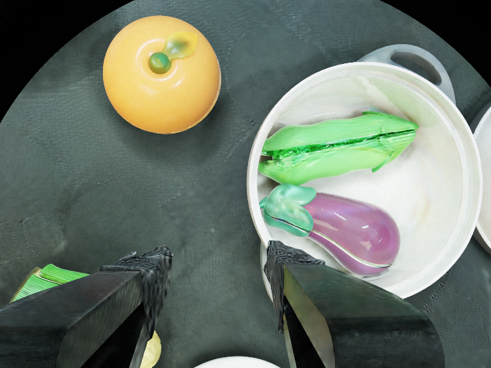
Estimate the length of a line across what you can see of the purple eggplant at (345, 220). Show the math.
True size: about 7.2 cm
Edges: (275, 187), (400, 247)
Apparent size = sqrt((400 - 275)^2 + (247 - 187)^2) = 139 px
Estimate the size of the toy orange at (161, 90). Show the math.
True size: about 5.6 cm
Edges: (161, 16), (161, 132)
Apparent size = 132 - 16 = 116 px
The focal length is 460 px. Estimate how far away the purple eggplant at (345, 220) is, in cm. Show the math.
Distance = focal length * true size / apparent size = 460 * 7.2 / 139 = 23.8 cm
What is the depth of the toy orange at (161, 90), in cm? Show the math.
Distance = focal length * true size / apparent size = 460 * 5.6 / 116 = 22.2 cm
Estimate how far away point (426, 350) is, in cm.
7.9
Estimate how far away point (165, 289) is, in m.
0.15
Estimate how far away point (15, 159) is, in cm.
25.6
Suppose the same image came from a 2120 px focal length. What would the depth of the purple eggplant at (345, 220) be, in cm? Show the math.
Distance = focal length * true size / apparent size = 2120 * 7.2 / 139 = 109.8 cm
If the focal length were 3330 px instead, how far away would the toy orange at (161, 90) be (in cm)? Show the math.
Distance = focal length * true size / apparent size = 3330 * 5.6 / 116 = 160.8 cm
